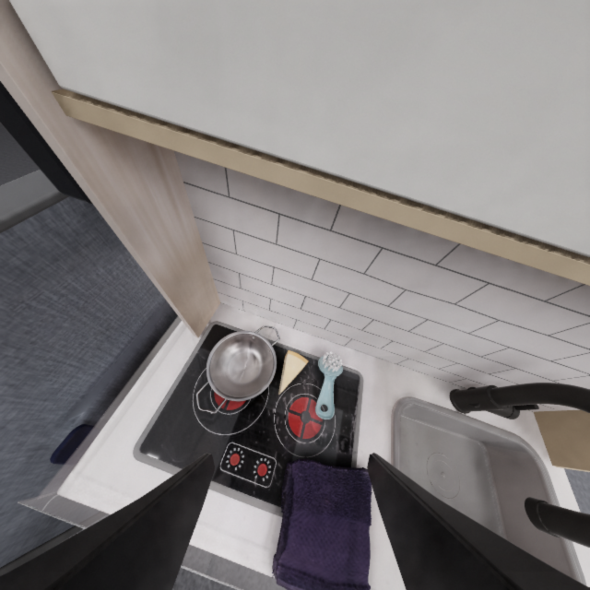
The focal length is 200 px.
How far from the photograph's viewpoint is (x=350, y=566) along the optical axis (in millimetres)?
205

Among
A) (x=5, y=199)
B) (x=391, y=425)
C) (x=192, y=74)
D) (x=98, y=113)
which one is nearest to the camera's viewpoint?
(x=192, y=74)

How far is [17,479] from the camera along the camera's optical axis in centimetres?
24.8

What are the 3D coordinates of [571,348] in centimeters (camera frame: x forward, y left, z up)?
(20.7, -29.2, -5.7)

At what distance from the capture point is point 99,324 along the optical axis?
0.929 feet

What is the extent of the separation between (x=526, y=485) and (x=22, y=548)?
2.480 ft

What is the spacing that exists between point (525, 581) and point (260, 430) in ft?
0.93

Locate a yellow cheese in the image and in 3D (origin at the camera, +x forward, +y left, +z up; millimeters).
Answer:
(291, 371), at (283, 5, -110)

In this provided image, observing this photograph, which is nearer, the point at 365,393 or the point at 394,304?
the point at 394,304

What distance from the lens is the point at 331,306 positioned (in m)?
0.27

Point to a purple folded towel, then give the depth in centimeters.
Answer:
[316,503], 22.4 centimeters

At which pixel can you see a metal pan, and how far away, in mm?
(236, 365), 308 mm

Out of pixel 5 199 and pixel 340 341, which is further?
pixel 340 341

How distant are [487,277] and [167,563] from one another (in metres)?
0.25

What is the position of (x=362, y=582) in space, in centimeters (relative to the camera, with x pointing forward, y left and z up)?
(20.2, -7.0, -29.6)

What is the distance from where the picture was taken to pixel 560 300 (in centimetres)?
16.8

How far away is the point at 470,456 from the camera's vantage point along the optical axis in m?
0.35

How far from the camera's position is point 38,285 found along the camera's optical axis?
204 mm

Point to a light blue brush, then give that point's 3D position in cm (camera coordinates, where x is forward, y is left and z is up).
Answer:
(335,367), at (30.1, -6.2, -11.1)

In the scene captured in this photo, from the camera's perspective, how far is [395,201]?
0.283ft

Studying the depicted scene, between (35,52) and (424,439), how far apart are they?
571 millimetres
